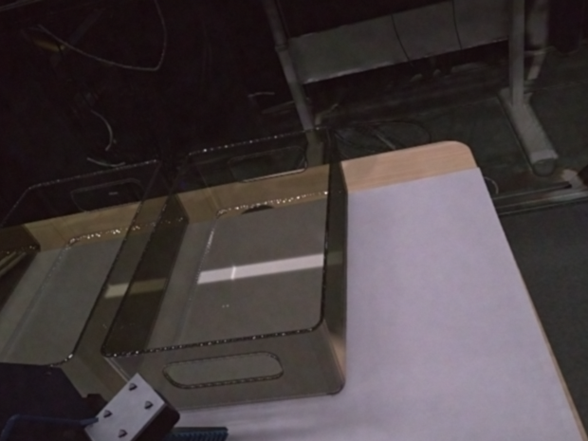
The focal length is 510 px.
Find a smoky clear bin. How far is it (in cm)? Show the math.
Location: (202, 327)
Edges: (135, 268), (347, 268)
Apparent size = 347 - 135 = 212 px
True size: about 16.8 cm
Distance from the camera = focal length * true size / apparent size = 510 * 16.8 / 212 = 40.4 cm
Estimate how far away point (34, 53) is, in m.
1.247
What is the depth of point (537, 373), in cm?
34.3
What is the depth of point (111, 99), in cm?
158.0
